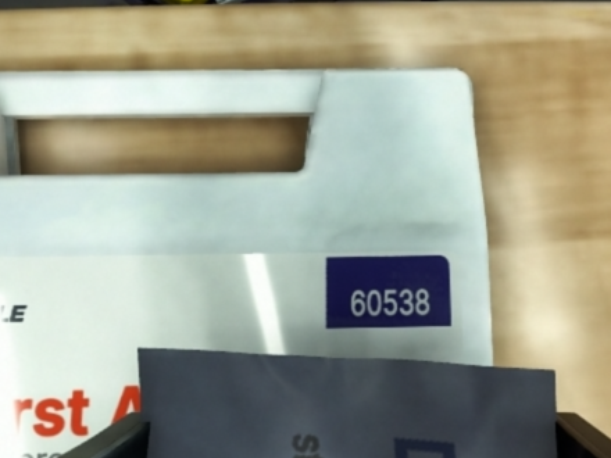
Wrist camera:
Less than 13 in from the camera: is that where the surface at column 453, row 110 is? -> yes
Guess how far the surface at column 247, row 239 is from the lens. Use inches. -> 5.7 in
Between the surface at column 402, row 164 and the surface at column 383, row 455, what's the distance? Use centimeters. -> 8.8 cm
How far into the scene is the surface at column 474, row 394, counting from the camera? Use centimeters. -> 8.9 cm
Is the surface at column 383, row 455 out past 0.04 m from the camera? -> yes
